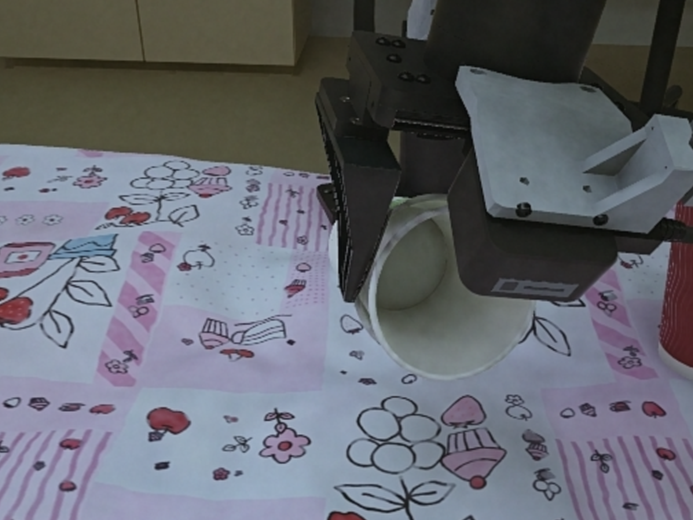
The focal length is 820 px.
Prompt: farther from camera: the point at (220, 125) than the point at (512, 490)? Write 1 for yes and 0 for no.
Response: 1

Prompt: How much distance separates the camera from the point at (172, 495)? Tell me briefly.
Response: About 43.2 cm from the camera.

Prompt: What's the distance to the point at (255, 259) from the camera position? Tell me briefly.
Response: Approximately 63.6 cm.

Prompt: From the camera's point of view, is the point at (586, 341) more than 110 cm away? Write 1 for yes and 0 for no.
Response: 0

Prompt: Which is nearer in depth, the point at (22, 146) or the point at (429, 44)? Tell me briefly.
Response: The point at (429, 44) is closer.

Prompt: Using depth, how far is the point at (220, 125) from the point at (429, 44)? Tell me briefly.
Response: About 189.9 cm, straight-line.

